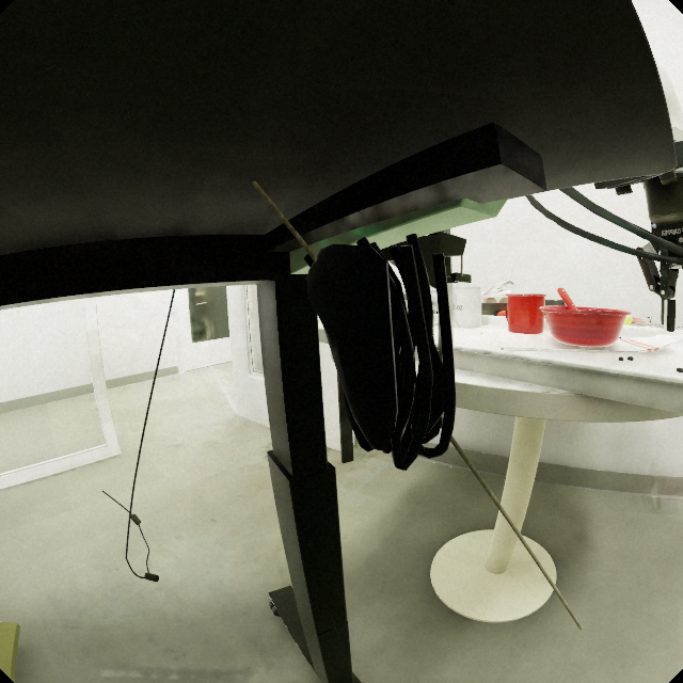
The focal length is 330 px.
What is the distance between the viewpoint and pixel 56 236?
0.166 m

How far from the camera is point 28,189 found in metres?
0.089

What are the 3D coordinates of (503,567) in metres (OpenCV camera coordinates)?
(0.459, 0.641, 0.689)

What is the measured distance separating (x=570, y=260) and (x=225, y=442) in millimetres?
1939

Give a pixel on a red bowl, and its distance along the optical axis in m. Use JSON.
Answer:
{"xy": [582, 332], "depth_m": 0.386}

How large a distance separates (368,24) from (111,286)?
0.771 feet

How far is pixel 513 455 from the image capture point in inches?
26.24

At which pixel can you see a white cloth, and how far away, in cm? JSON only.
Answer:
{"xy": [645, 345], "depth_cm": 36.0}

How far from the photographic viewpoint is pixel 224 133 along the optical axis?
100 mm

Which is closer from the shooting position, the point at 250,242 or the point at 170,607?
the point at 250,242

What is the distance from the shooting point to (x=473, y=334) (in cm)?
60.6

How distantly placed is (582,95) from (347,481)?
58.00 inches

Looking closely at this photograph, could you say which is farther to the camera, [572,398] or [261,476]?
[261,476]

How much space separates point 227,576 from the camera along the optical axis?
77.7cm

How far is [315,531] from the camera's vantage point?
31.1 cm

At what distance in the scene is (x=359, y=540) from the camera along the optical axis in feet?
3.179

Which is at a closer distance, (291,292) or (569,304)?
(291,292)

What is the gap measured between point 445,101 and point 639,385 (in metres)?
0.256

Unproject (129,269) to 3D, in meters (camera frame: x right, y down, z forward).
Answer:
(-0.159, -0.054, 0.205)
